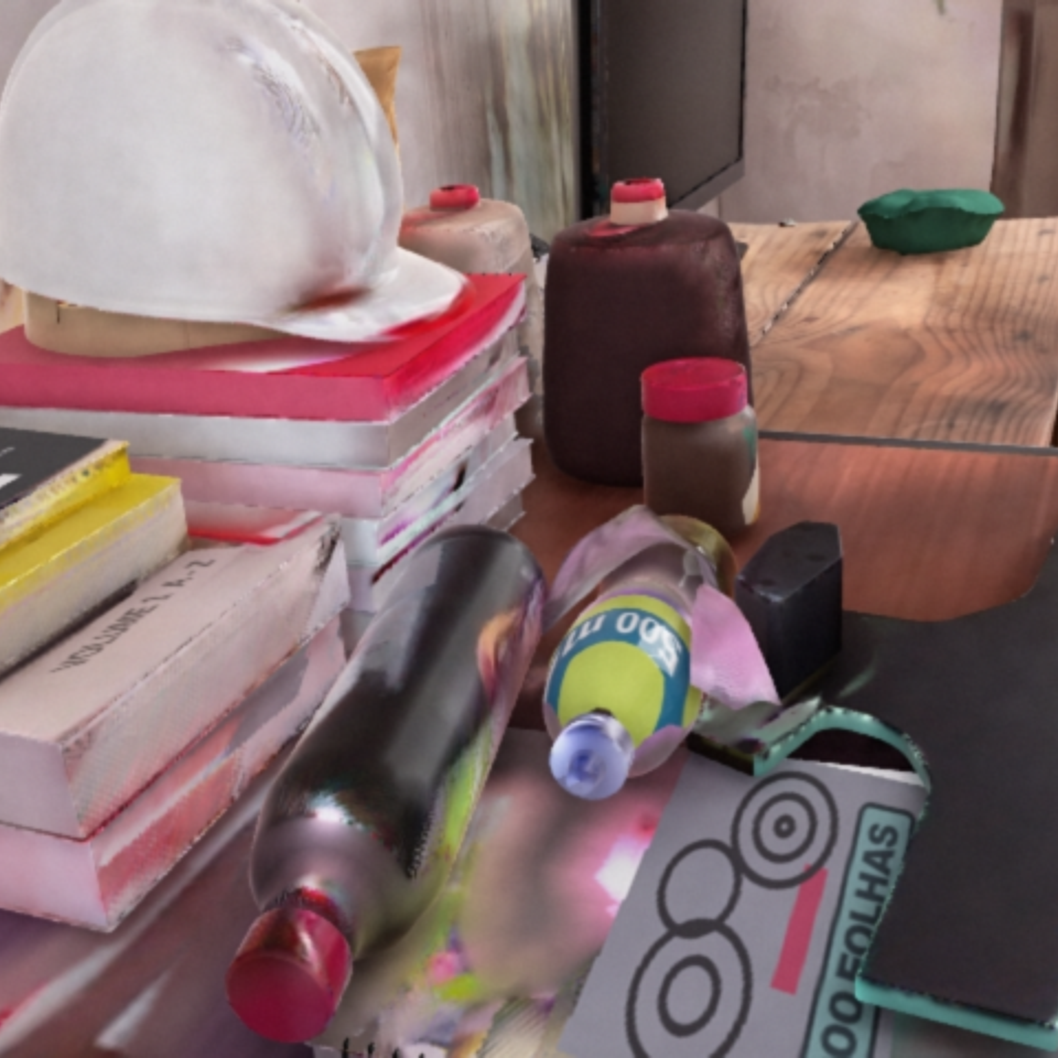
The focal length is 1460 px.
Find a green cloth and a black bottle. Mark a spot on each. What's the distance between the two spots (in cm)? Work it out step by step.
Green cloth: pixel (915, 219), depth ≈ 165.2 cm
Black bottle: pixel (428, 682), depth ≈ 56.2 cm
Difference in the image plane ≈ 69.6 cm
Depth difference = 165.2 - 56.2 = 109.0 cm
Straight-line distance = sqrt(difference in the image plane^2 + depth difference^2) = sqrt(69.6^2 + 109.0^2) = 129.3 cm
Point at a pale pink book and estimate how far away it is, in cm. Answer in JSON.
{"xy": [62, 737], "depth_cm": 51.2}
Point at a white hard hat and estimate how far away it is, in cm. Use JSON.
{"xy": [221, 144], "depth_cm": 71.4}
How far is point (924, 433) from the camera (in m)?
1.154
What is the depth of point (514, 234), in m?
0.940
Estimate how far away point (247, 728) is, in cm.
64.1
